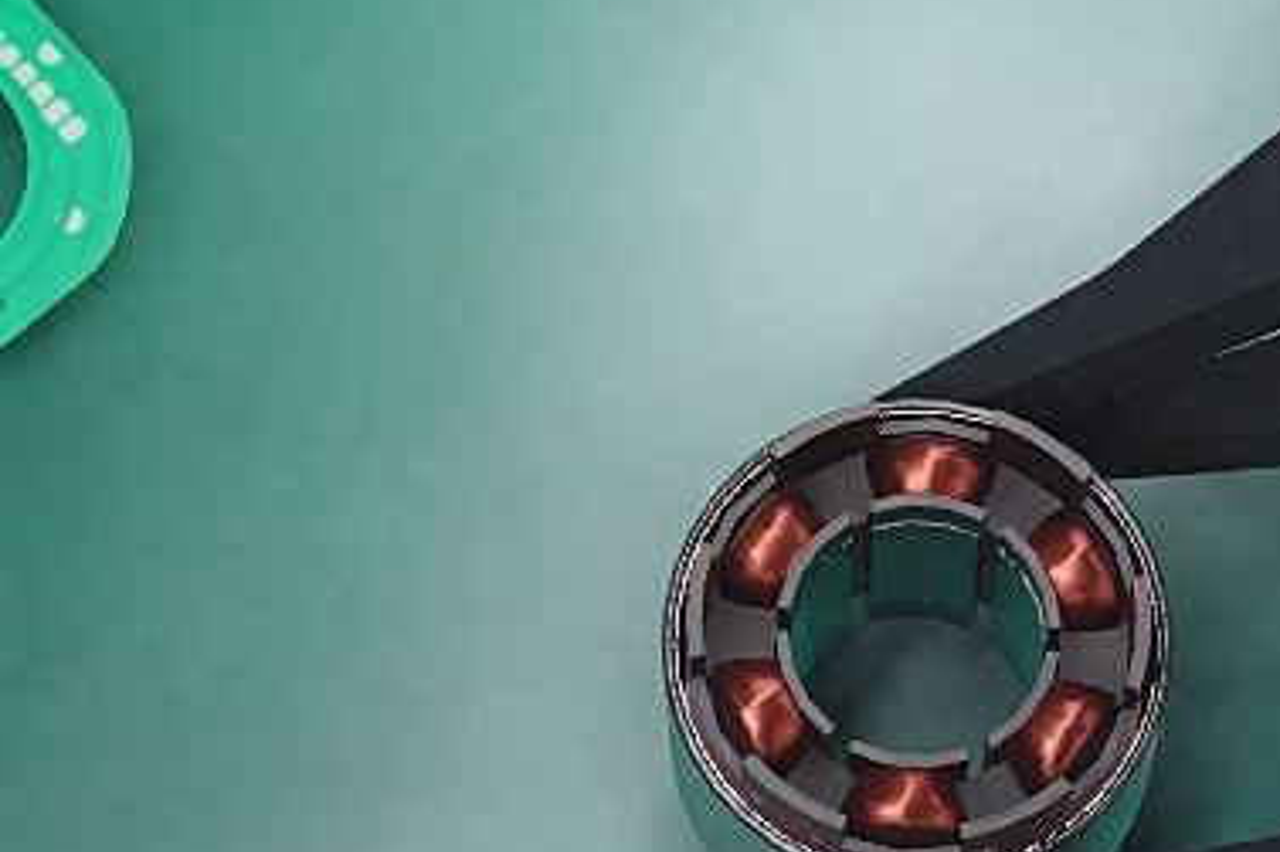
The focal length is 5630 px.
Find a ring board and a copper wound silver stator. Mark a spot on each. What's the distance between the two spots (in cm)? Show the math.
Ring board: pixel (76, 110), depth ≈ 55.1 cm
Copper wound silver stator: pixel (965, 473), depth ≈ 50.1 cm
Offset across the image ≈ 9.4 cm
Depth offset = 55.1 − 50.1 = 5.0 cm
Total distance = √(offset across the image² + depth offset²) = √(9.4² + 5.0²) = 10.6 cm
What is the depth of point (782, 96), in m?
0.560
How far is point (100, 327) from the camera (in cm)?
54.7
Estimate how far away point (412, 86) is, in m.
0.558
